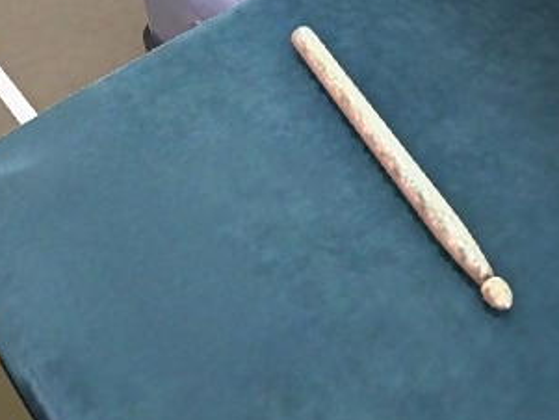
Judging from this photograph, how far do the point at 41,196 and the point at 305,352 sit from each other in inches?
7.59

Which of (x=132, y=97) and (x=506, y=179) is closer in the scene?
(x=506, y=179)

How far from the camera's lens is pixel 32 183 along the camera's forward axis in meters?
0.587

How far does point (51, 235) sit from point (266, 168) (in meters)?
0.134

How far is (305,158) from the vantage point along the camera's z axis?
1.910 feet

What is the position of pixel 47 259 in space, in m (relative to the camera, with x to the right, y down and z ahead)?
(-0.134, 0.028, 0.553)

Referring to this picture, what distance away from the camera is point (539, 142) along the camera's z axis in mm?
576

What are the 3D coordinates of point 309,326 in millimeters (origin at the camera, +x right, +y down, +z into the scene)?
(15, 61, 516)

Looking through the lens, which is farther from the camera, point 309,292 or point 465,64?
point 465,64

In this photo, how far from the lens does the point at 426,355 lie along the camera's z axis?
0.501 meters

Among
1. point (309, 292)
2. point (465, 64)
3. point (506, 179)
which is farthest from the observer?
point (465, 64)

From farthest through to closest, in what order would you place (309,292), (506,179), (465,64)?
(465,64), (506,179), (309,292)

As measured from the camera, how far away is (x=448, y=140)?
1.910ft

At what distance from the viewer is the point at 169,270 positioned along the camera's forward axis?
54.2 cm

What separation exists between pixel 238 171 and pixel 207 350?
0.119 m

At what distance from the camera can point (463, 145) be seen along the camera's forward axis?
579 mm

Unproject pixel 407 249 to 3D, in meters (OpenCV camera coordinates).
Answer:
(0.071, 0.022, 0.539)

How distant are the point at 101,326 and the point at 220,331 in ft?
0.215

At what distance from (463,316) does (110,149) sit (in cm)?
23.9

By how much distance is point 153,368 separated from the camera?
508 millimetres

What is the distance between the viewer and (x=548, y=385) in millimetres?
487

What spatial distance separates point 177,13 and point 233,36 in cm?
67.0
